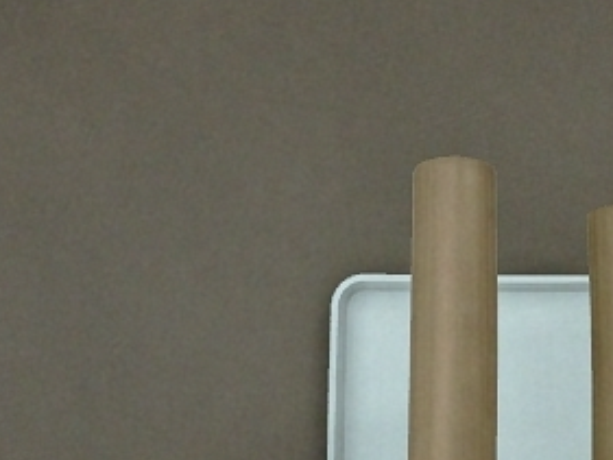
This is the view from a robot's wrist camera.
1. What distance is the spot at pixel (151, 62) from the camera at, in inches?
Approximately 11.1 in.
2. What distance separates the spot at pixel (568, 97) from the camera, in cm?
Approximately 24.4 cm.
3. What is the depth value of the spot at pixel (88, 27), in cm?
Approximately 29.5 cm.
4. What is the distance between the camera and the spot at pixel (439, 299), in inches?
Approximately 4.1 in.
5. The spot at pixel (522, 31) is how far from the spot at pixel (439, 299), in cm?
Approximately 19.1 cm.
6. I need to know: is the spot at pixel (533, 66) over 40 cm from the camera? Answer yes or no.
No.
